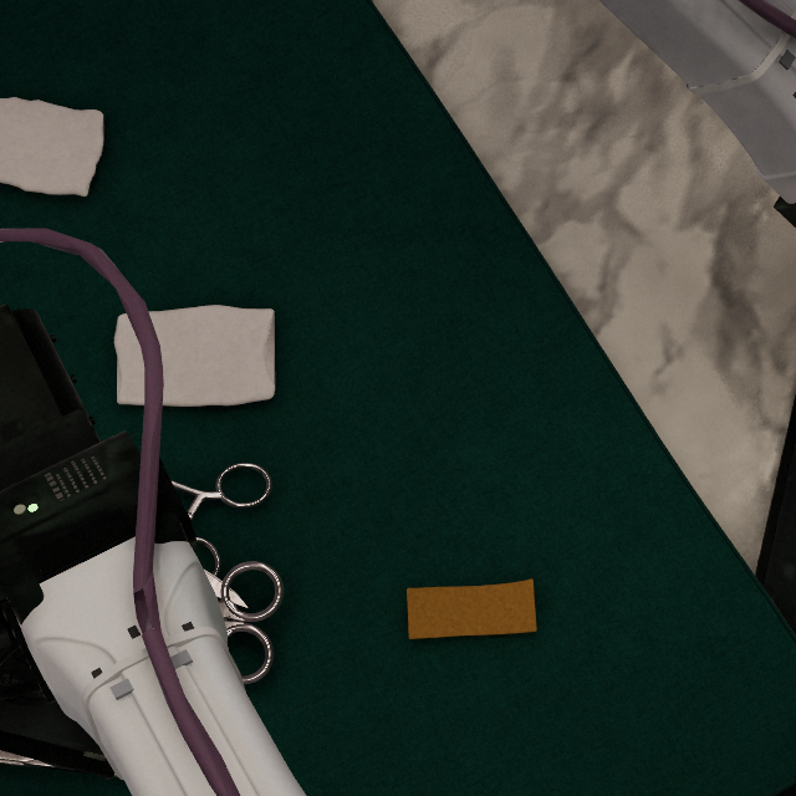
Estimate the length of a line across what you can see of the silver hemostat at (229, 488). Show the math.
Actual size ≈ 3.6 cm
Endpoints: (194, 498), (271, 478)
Size in the image = √((271 - 194)² + (498 - 478)²) = 80 px
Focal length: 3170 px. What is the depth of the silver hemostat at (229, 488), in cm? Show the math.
Distance from the camera = focal length · actual size / size in the image = 3170 · 3.6 / 80 = 142.7 cm
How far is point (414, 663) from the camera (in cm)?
141.0
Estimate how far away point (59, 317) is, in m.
1.489
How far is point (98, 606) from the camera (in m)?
1.050
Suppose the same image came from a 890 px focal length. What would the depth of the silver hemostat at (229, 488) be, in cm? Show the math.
Distance from the camera = focal length · actual size / size in the image = 890 · 3.6 / 80 = 40.0 cm
